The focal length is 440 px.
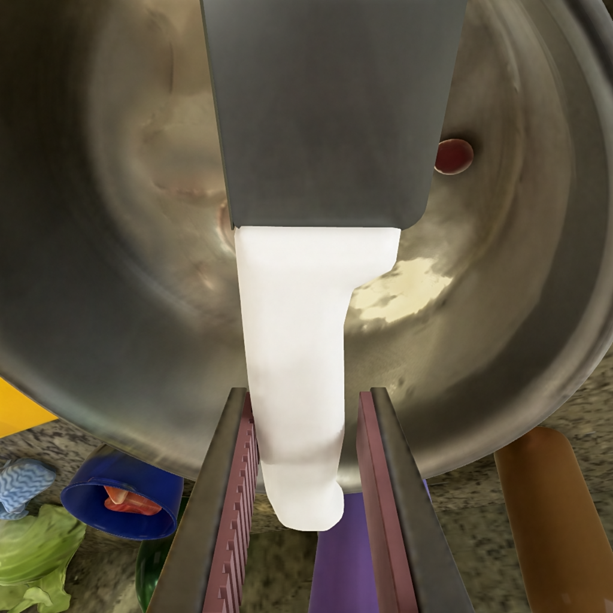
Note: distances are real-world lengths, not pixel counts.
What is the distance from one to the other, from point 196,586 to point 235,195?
0.06 meters

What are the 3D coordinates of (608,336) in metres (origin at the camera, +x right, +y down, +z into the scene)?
(0.093, 0.009, 0.135)

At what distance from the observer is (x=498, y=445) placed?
0.590ft

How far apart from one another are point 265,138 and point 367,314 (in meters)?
0.23

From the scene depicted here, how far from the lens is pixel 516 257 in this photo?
205 mm

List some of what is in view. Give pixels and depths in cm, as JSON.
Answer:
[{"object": "kitchen knife", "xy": [324, 151], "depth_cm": 6.5}, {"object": "small red tomato scrap", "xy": [458, 151], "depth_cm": 21.2}]

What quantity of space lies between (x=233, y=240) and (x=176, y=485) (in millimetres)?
275

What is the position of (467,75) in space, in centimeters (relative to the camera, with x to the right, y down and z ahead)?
(7.2, -10.4, 19.8)

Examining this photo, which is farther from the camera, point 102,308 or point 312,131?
point 102,308

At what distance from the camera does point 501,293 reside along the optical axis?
0.21 m

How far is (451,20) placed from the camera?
0.05m

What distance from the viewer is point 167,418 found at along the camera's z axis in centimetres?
24.6

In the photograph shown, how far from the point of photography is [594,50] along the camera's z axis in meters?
0.09

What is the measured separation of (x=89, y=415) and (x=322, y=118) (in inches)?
8.41

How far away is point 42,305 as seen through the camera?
222 millimetres

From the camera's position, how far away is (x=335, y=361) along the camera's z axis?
3.56 inches

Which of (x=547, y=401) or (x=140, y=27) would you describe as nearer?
(x=547, y=401)
